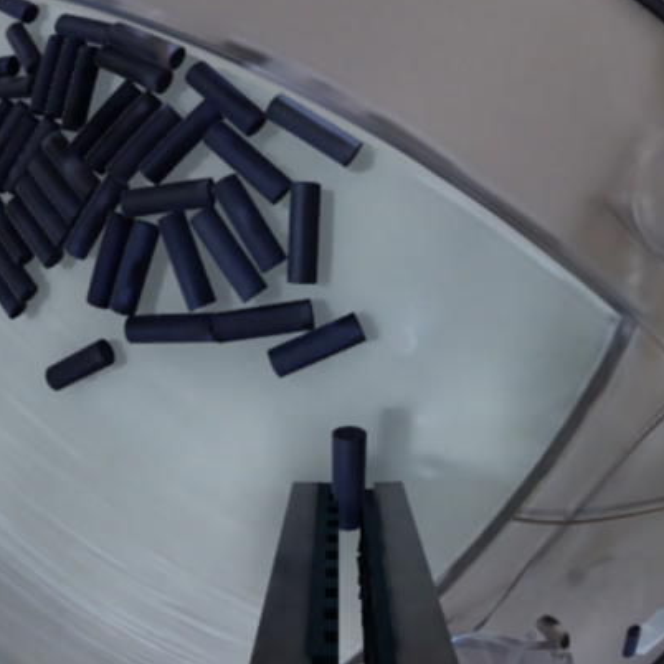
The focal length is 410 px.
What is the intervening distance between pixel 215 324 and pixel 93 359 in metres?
0.032

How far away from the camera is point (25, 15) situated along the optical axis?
69mm

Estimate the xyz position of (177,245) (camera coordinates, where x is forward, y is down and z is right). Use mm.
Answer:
(78, -17, -31)

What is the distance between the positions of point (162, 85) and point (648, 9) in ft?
0.431

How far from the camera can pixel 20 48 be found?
67mm

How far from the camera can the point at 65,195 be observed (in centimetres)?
7.6

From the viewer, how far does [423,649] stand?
0.039m

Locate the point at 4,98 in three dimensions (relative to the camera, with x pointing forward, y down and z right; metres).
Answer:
(0.072, -0.060, -0.087)

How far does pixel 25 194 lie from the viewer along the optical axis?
0.076m

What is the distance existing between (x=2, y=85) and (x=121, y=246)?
6.2 centimetres

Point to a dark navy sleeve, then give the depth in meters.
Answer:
[355, 463], 0.070 meters

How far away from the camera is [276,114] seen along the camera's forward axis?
0.241ft

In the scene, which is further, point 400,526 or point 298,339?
point 298,339

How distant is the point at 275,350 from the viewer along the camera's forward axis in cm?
8.4

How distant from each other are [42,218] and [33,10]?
0.067 m

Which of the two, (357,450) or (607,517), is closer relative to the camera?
(357,450)

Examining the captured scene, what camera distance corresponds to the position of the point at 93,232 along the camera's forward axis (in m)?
0.079
